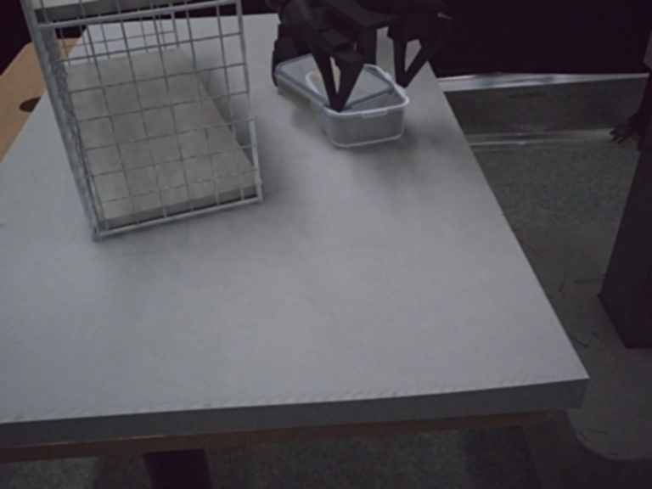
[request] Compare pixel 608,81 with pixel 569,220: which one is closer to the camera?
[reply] Pixel 569,220.
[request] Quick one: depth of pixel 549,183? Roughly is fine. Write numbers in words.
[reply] One hundred eighty-three centimetres.
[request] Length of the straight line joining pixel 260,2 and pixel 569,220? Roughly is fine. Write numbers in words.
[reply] Ninety-eight centimetres.
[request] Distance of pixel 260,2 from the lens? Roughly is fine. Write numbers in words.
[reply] One hundred seventy-five centimetres.
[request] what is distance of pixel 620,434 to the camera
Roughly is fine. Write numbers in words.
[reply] Eighty-six centimetres.
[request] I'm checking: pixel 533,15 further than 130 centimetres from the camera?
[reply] Yep.
